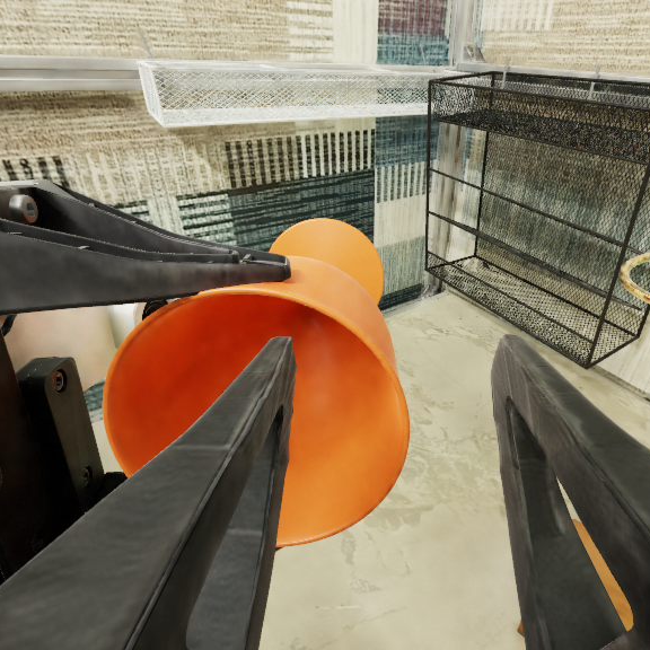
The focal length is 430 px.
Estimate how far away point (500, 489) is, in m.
0.48
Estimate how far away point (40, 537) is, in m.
0.14
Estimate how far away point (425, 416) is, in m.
0.57
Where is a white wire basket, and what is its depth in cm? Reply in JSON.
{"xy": [160, 67], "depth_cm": 40.7}
